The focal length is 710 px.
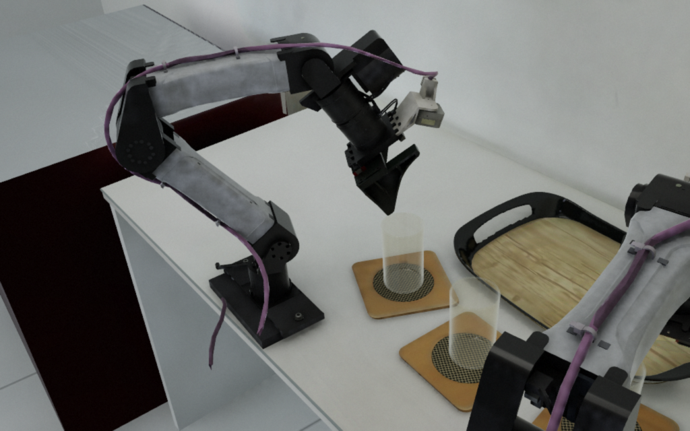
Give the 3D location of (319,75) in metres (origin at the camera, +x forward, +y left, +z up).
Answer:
(0.944, 0.034, 0.186)

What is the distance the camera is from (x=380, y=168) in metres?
1.01

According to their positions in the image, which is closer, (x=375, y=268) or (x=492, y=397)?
(x=492, y=397)

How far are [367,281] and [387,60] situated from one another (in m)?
0.42

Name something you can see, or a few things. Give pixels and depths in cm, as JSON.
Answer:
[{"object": "clear glass", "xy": [401, 247], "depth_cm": 110.1}, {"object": "square coaster", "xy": [377, 308], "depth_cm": 113.4}]

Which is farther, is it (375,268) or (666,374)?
(375,268)

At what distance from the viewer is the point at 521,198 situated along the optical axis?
130.7 cm

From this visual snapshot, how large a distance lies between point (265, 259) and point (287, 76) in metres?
0.29

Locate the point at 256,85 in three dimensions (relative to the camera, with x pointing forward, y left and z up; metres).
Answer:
(0.941, 0.118, 0.173)

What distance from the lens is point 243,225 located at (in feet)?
3.46

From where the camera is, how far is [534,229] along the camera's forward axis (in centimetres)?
128.5

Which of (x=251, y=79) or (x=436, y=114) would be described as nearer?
(x=251, y=79)

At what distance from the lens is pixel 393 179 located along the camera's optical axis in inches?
40.80

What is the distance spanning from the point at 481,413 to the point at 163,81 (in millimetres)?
625

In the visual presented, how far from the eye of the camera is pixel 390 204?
3.483ft

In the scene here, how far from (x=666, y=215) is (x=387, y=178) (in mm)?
529

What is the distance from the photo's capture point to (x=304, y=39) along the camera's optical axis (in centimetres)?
96.0

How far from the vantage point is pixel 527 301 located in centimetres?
112.7
